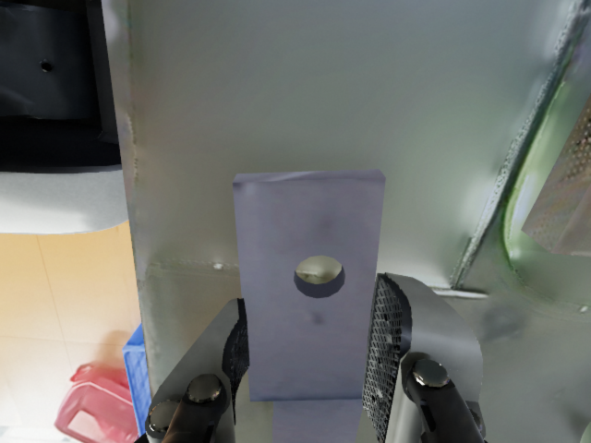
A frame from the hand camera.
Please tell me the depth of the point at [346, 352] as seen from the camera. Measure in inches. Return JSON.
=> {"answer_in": 5.5}
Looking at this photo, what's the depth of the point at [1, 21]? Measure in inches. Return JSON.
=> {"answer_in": 20.7}
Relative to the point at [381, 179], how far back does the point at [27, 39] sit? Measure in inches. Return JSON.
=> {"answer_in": 17.4}
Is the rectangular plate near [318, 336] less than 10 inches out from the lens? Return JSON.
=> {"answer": true}
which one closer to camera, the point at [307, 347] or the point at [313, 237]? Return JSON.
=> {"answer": "point at [313, 237]"}
